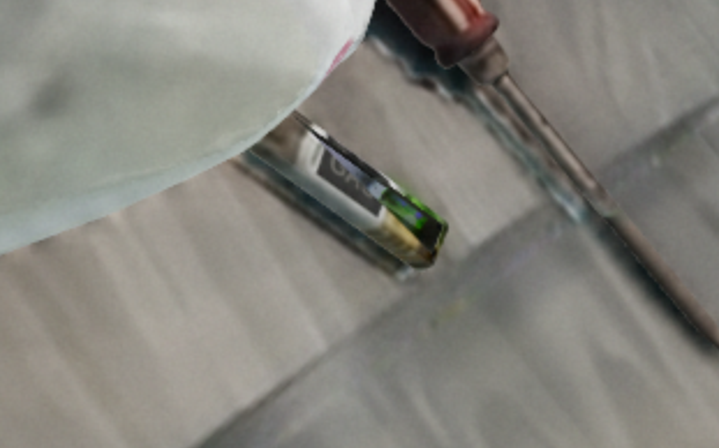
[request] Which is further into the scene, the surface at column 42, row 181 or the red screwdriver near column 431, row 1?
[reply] red screwdriver near column 431, row 1
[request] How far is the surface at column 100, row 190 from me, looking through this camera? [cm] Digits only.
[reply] 31.8
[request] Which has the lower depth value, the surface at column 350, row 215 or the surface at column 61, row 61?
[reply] surface at column 61, row 61
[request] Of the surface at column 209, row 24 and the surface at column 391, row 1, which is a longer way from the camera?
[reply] surface at column 391, row 1
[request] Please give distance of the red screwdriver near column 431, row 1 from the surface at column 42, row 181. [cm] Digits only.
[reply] 27.3
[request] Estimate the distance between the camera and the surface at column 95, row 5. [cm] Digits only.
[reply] 29.6
